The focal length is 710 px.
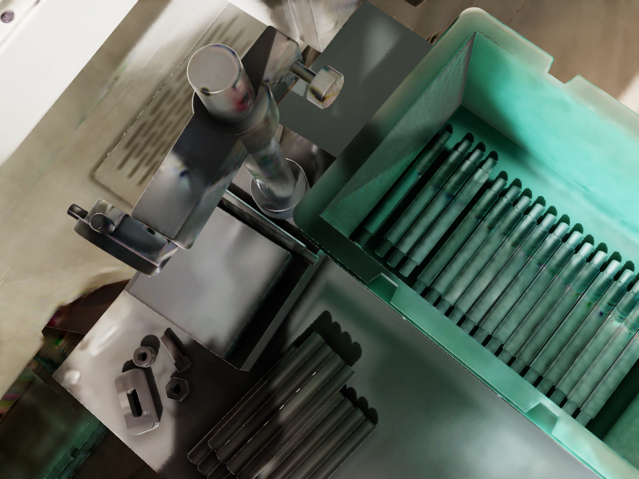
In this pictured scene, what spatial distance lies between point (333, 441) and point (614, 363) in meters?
0.235

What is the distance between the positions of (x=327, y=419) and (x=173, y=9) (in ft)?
1.813

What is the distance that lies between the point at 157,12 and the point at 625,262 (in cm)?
59.7

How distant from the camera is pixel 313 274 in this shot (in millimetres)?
630

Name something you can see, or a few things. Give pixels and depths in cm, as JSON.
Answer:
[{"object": "dark metal bar", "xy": [308, 470], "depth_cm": 58.7}]

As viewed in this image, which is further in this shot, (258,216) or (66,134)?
(66,134)

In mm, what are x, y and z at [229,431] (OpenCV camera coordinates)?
(-74, 159, 591)

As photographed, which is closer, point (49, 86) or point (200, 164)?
point (200, 164)

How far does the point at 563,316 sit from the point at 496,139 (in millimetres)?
163

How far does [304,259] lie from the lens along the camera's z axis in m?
0.588

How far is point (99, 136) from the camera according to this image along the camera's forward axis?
910 mm

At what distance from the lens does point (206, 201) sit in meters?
0.420

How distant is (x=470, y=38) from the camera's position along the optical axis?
510 mm

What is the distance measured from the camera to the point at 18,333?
3.393ft

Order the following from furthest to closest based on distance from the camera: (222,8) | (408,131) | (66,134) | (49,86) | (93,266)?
(93,266) → (222,8) → (66,134) → (49,86) → (408,131)

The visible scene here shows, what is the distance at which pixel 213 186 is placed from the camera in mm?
418

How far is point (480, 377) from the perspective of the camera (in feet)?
1.576

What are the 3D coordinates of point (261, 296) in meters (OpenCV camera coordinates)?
(-0.046, 0.045, 0.570)
